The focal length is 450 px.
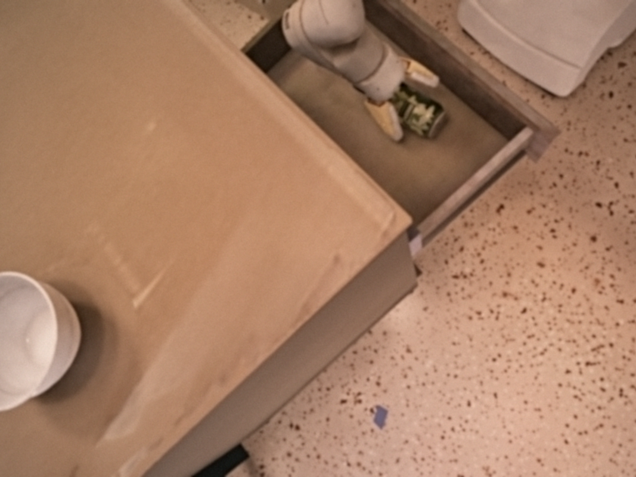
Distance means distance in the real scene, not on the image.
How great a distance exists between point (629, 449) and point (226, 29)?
1.64 m

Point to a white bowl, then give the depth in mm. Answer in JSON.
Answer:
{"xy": [31, 330], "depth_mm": 475}

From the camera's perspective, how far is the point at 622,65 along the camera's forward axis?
1208 millimetres

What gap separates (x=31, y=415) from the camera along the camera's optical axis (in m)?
0.46

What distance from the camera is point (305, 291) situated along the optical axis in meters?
0.42

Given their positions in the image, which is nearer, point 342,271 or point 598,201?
point 342,271

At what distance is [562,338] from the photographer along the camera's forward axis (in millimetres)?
1133

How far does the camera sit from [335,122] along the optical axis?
93.1 centimetres

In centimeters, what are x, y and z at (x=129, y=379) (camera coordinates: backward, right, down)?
(-44.5, -18.7, 13.9)

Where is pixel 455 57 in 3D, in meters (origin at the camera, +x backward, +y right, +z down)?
(-0.794, 0.239, -0.315)

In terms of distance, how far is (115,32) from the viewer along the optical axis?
1.710ft

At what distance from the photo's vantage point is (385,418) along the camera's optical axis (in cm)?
119.5

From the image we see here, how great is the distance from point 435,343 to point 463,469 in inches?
12.18

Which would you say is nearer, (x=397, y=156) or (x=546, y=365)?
(x=397, y=156)

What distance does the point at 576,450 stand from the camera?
108.7 centimetres

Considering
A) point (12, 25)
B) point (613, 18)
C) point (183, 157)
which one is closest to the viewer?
point (183, 157)

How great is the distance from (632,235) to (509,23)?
60.3 centimetres

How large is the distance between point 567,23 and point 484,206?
457 millimetres
